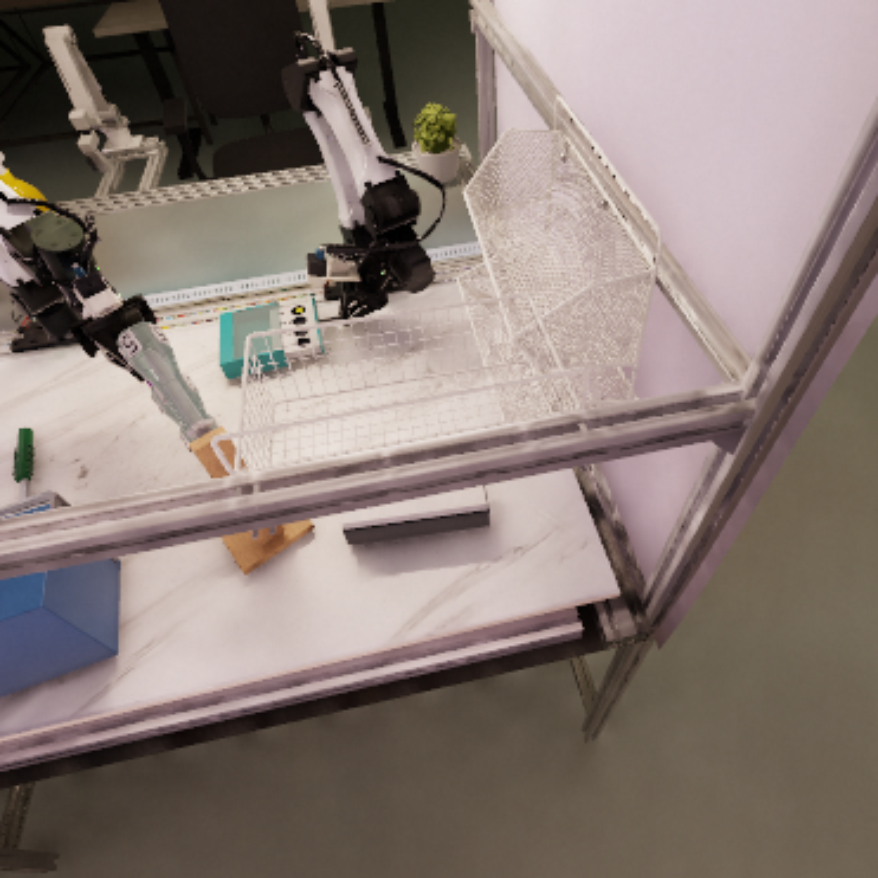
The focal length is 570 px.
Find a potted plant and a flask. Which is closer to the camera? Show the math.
Potted plant: pixel (436, 136), depth ≈ 133.2 cm
Flask: pixel (155, 356), depth ≈ 63.2 cm
Comparison: 63.2 < 133.2
Closer to the camera: flask
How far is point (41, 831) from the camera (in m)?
1.24
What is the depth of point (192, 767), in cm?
130.4
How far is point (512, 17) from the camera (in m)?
0.94
